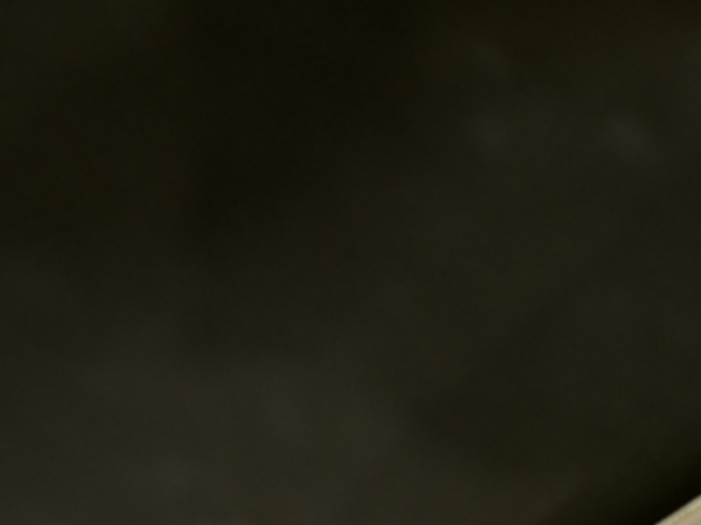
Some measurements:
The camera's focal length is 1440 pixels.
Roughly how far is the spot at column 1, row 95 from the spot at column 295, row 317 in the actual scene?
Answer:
31 millimetres
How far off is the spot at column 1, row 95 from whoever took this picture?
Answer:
123 millimetres
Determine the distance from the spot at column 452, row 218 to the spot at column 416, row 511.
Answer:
26 millimetres
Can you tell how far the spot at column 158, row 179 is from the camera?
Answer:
123 millimetres
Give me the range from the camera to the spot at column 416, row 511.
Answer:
125 millimetres
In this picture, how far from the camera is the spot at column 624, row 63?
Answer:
121 millimetres
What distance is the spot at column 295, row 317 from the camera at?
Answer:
124 millimetres
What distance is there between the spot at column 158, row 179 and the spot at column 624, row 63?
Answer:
41 millimetres
